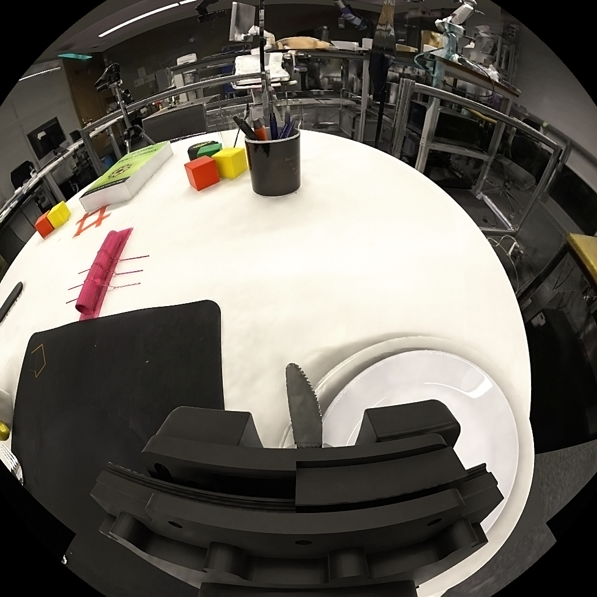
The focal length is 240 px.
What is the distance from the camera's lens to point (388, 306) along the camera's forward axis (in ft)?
0.825

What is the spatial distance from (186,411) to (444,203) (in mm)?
491

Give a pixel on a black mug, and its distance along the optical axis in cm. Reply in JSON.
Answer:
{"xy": [276, 166], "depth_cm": 32.7}

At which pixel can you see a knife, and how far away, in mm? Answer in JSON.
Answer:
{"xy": [300, 387], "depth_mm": 166}

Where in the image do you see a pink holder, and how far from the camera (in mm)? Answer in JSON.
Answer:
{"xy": [87, 309], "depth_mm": 253}

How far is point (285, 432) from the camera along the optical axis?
160 millimetres

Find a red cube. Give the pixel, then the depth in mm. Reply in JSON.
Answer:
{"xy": [201, 174], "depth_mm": 389}

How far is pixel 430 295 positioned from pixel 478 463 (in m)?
0.191

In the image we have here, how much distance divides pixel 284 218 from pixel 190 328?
20.4 cm

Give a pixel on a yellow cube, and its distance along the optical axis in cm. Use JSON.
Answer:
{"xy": [56, 218], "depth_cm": 39.8}

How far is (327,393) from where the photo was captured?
0.593 feet

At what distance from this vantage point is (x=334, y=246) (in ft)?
1.003

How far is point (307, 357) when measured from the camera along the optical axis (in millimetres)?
221

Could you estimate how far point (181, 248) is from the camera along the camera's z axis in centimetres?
31.6

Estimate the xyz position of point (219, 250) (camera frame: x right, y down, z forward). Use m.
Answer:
(-0.104, -0.063, 0.308)

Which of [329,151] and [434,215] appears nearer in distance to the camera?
[434,215]

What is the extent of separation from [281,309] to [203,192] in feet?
1.002

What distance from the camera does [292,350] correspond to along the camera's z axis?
0.743 ft

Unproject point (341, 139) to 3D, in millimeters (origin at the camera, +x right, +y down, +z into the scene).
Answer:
(117, -433, 563)

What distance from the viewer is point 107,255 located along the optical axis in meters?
0.292

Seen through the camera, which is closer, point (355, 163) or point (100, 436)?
point (100, 436)

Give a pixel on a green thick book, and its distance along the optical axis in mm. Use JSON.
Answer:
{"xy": [145, 162], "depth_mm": 452}
